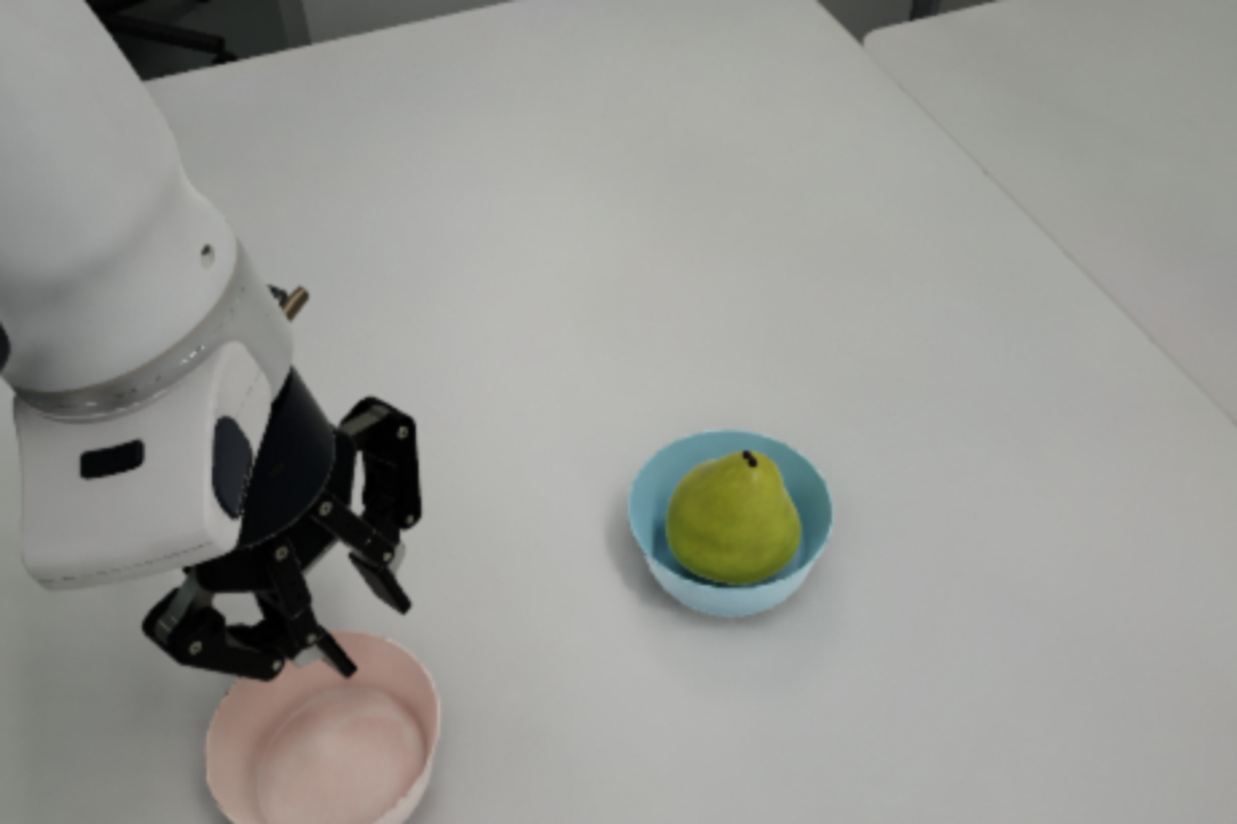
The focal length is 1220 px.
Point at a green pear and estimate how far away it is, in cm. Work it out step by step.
Pixel: (744, 535)
Endpoints: (709, 459), (750, 582)
Apparent size = √((750 − 709)² + (582 − 459)²) = 130 px
Physical size ≈ 7.6 cm
Distance from the camera = focal length × physical size ÷ apparent size = 1220 × 7.6 ÷ 130 = 71.3 cm
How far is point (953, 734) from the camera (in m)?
0.650
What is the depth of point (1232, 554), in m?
0.722
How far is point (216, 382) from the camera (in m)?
0.387
